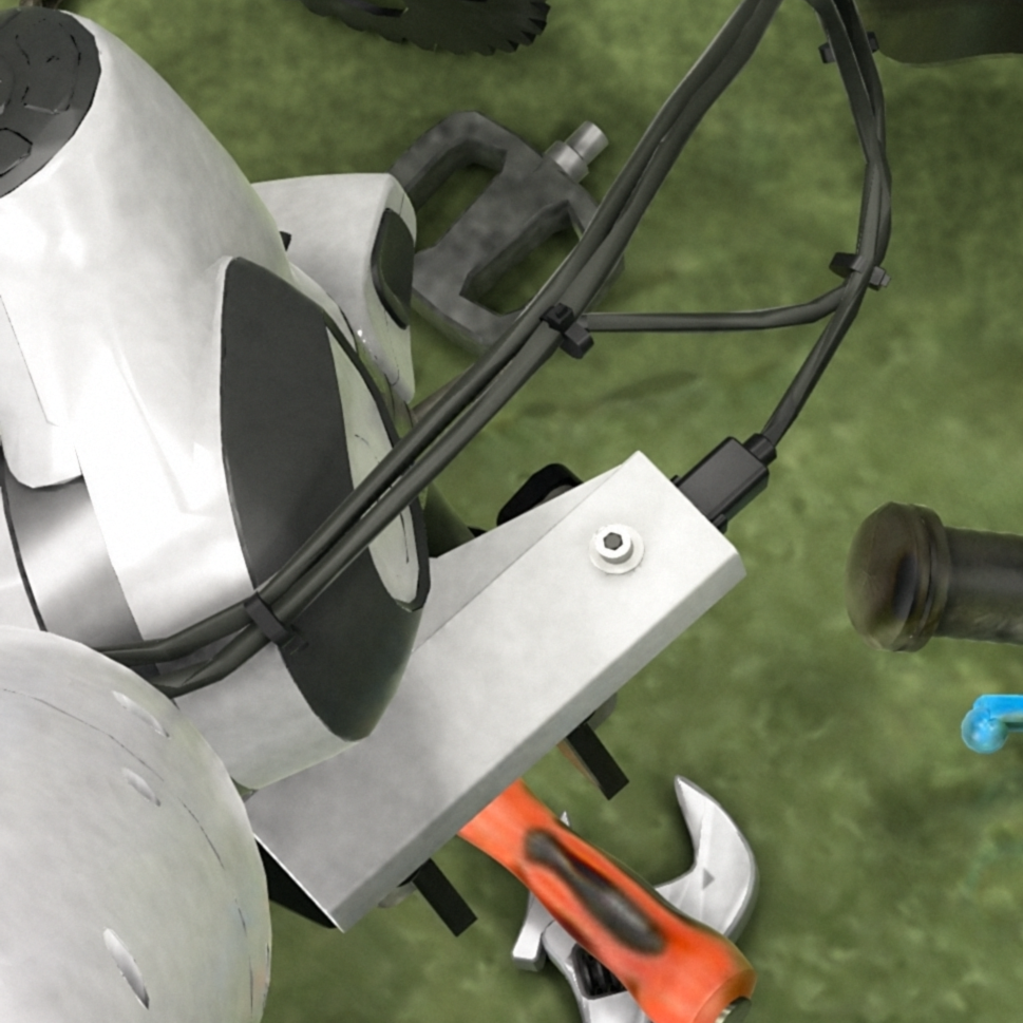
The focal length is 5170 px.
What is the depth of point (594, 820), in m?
1.53
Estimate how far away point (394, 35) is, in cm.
161.7
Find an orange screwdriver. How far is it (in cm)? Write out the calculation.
Location: (713, 993)
Edges: (581, 946), (645, 880)
Size in pixels = sqrt((645 - 581)**2 + (946 - 880)**2) = 92 px
True size ~ 2.6 cm
Distance from the camera = focal length * true size / size in pixels = 5170 * 2.6 / 92 = 146.1 cm
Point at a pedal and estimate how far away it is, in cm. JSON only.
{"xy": [511, 213], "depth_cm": 157.9}
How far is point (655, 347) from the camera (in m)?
1.58
